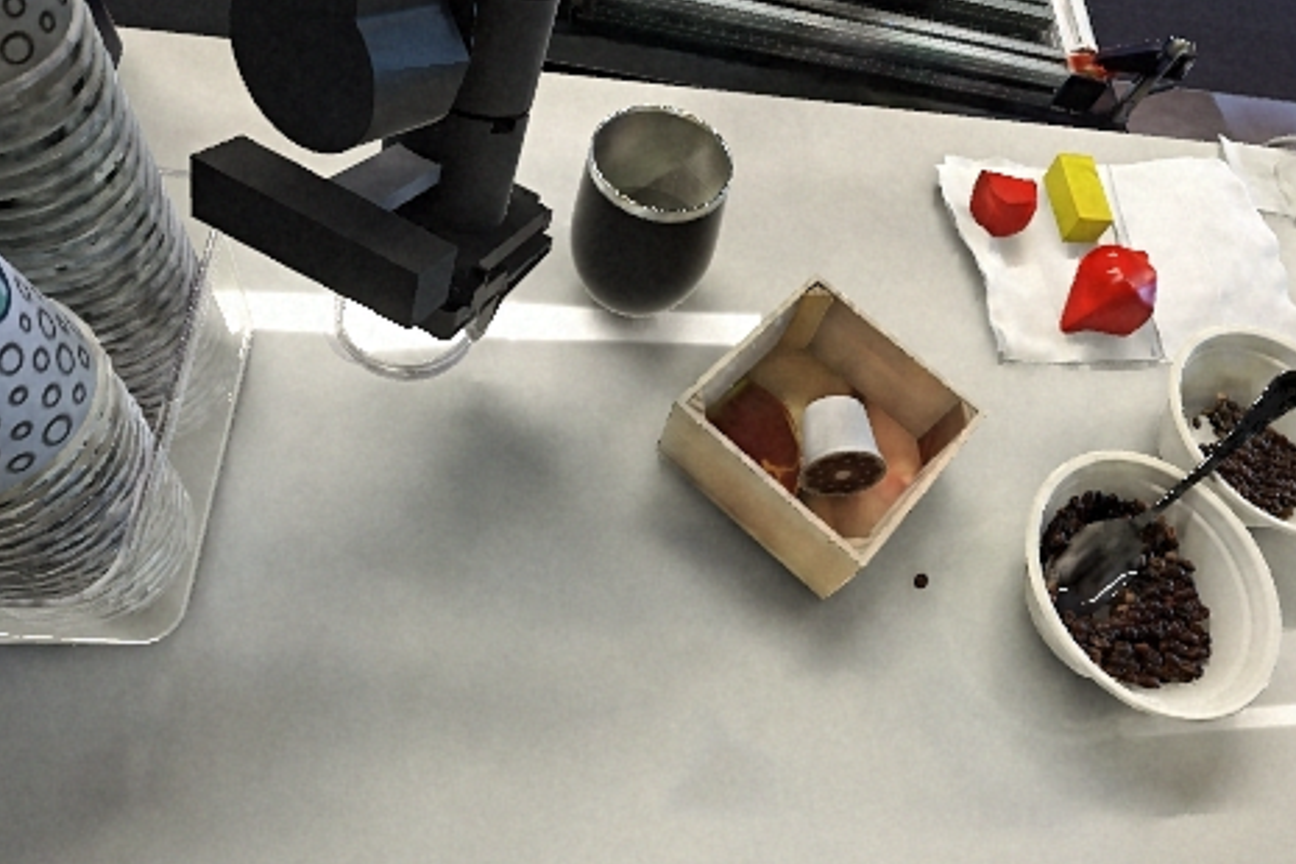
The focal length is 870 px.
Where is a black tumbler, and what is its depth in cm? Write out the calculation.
Pixel: (659, 171)
Edges: (623, 314), (674, 108)
Apparent span = √((674 - 623)² + (314 - 108)²) = 212 px
True span ≈ 12.2 cm
Distance from the camera = focal length × true span / apparent span = 870 × 12.2 / 212 = 50.1 cm
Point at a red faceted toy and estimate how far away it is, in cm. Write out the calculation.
Pixel: (1102, 282)
Edges: (1106, 333), (1111, 245)
Apparent span = √((1111 - 1106)² + (333 - 245)²) = 88 px
True span ≈ 6.2 cm
Distance from the camera = focal length × true span / apparent span = 870 × 6.2 / 88 = 61.3 cm
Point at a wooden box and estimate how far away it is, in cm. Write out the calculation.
Pixel: (898, 391)
Edges: (736, 523), (897, 339)
Apparent span = √((897 - 736)² + (523 - 339)²) = 244 px
True span ≈ 14.4 cm
Distance from the camera = focal length × true span / apparent span = 870 × 14.4 / 244 = 51.3 cm
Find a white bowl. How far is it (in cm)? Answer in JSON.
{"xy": [1244, 664], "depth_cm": 48.3}
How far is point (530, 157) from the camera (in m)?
0.599
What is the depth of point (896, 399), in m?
0.544
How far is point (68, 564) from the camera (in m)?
0.339
